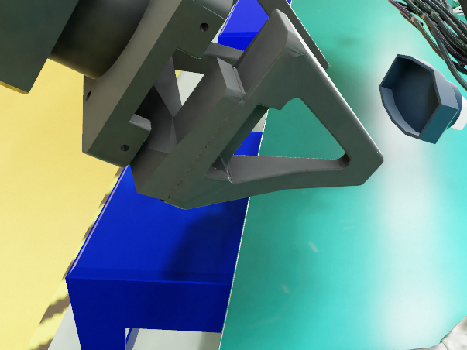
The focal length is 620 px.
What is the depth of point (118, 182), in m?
1.041
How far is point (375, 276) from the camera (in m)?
0.412
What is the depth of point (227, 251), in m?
0.875
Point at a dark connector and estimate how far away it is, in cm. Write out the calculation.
Position in the image: (415, 93)
Endpoints: (397, 126), (439, 71)
Span in pixels = √((439 − 397)² + (126 − 71)²) = 69 px
True span ≈ 3.2 cm
Depth = focal length × true span / span in pixels = 620 × 3.2 / 69 = 28.8 cm
